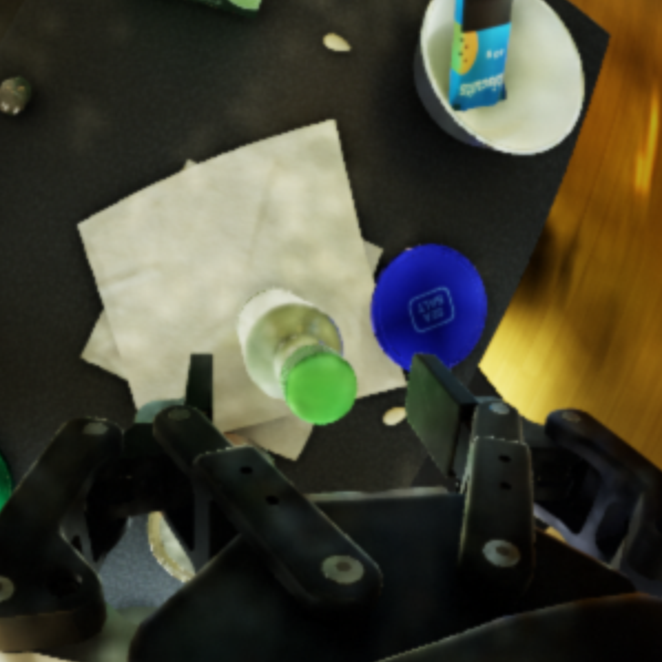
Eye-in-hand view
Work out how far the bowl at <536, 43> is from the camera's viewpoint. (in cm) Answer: 32.1cm
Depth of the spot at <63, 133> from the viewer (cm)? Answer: 30.7cm
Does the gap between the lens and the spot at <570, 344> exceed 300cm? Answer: no
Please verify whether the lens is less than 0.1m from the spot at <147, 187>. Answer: no
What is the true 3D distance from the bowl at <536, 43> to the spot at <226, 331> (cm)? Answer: 28.5cm
